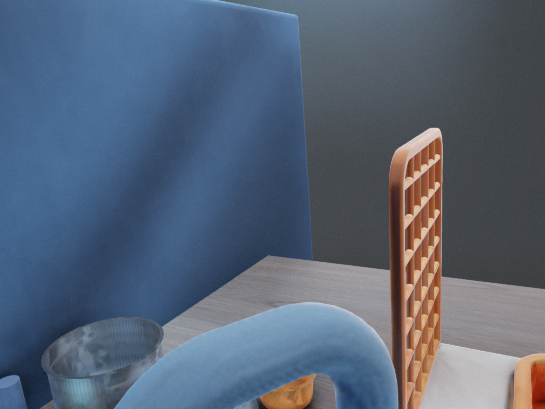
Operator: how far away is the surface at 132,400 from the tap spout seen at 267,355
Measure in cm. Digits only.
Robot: 3.1
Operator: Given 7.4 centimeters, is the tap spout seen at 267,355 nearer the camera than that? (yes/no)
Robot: no
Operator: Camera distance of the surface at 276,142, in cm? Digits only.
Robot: 95.8
